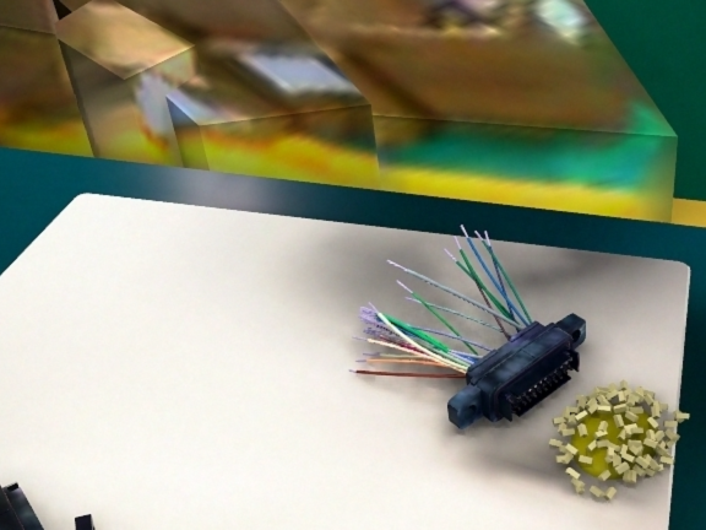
Work out how far the connector at 521,364 is from the camera's viewpoint.
1.9 ft.
Given the spot at pixel 287,231 and the spot at pixel 639,207, return the one closer to the camera.
The spot at pixel 287,231.
what is distance of the spot at pixel 459,124 to the camera
6.1 ft.
What's the distance from my viewpoint to the spot at pixel 240,117?
6.2 ft.
Can you estimate how far the connector at 521,364 is from the spot at pixel 0,351?
1.0 ft.
